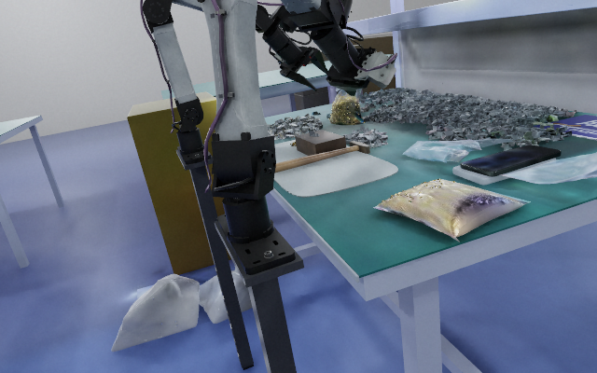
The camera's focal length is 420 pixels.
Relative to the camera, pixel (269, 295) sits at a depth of 64.0 cm.
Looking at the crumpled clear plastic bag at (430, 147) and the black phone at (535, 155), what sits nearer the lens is the black phone.
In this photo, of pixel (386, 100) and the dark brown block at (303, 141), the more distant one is pixel (386, 100).
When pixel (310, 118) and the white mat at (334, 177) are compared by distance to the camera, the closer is the white mat at (334, 177).
